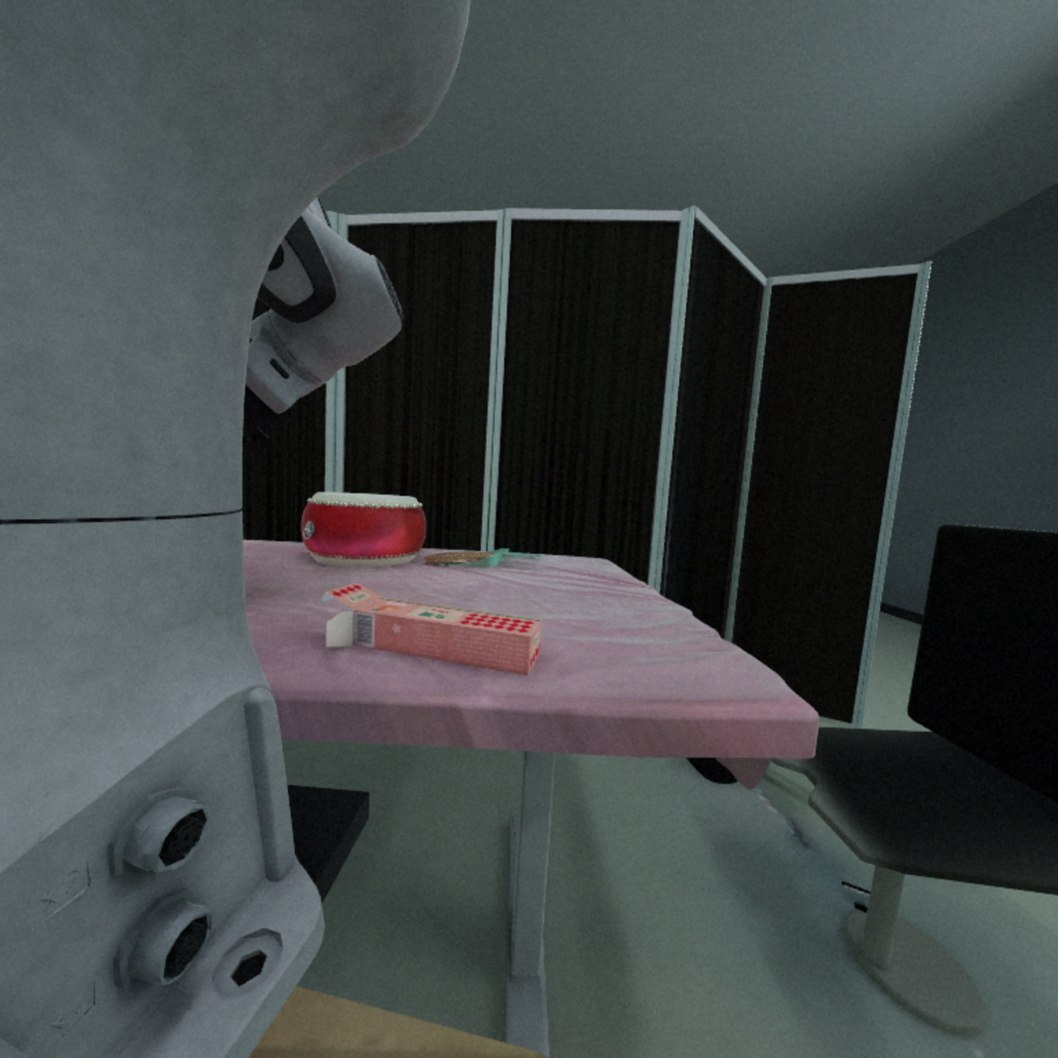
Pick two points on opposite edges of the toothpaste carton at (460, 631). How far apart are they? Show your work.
Actual size ≈ 19.4 cm
Opposite edges: (337, 614), (539, 642)
Size in the image = √((539 - 337)² + (642 - 614)²) = 204 px
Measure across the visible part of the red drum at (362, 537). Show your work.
Actual size ≈ 13.8 cm
Opposite edges: (362, 567), (364, 493)
Size in the image = √((364 - 362)² + (567 - 493)²) = 74 px
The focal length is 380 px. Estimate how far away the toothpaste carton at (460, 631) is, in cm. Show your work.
Depth = focal length × actual size / size in the image = 380 × 19.4 / 204 = 36.1 cm
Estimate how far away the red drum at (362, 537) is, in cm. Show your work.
Depth = focal length × actual size / size in the image = 380 × 13.8 / 74 = 70.9 cm
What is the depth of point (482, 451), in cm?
130.6
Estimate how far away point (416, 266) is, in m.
1.283
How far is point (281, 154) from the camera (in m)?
0.119
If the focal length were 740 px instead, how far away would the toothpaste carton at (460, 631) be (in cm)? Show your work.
Depth = focal length × actual size / size in the image = 740 × 19.4 / 204 = 70.4 cm
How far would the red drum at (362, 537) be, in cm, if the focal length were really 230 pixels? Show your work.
Depth = focal length × actual size / size in the image = 230 × 13.8 / 74 = 42.9 cm
